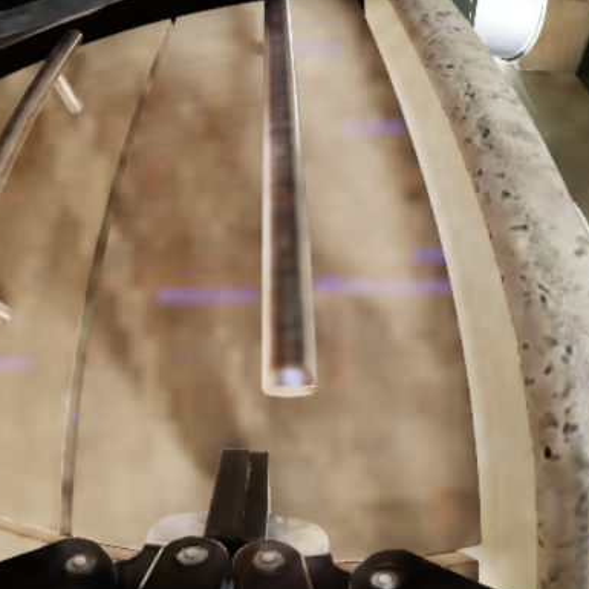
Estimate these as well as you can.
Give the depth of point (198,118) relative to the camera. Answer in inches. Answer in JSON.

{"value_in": 7}

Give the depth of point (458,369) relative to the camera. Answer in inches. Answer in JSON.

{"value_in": 5}

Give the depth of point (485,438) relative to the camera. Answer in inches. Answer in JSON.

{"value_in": 4}

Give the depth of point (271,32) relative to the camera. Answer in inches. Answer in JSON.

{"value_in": 6}

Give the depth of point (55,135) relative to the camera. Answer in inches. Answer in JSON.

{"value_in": 7}

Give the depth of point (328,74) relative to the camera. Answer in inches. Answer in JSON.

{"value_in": 7}

